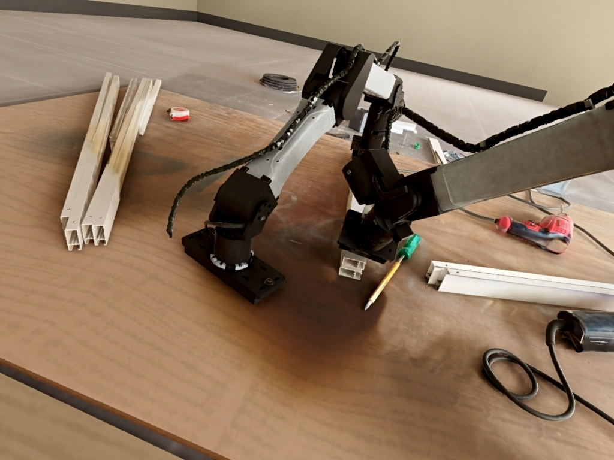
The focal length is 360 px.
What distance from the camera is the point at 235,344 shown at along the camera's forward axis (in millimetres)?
503

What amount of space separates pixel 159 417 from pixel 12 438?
13.7 cm

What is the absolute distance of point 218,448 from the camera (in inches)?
15.14

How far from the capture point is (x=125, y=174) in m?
0.836

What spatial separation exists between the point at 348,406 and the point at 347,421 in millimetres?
21

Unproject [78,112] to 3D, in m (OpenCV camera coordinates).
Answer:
(-0.743, -0.384, 1.157)

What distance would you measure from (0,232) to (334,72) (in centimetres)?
66.1

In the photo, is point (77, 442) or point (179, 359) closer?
point (77, 442)

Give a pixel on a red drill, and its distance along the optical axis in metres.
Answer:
[553,227], 0.910 metres

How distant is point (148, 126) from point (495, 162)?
110.4 cm

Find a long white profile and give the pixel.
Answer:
[523, 285]

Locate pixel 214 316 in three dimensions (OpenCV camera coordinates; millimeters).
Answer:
(-139, 131, 538)

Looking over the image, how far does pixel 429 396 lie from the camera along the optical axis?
488 millimetres

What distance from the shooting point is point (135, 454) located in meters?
0.366

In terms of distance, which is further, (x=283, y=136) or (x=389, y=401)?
(x=283, y=136)

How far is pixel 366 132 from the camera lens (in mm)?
918

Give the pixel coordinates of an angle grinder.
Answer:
(584,324)

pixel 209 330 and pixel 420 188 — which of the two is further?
pixel 209 330

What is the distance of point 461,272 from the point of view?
0.682 m

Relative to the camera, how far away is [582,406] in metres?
0.519
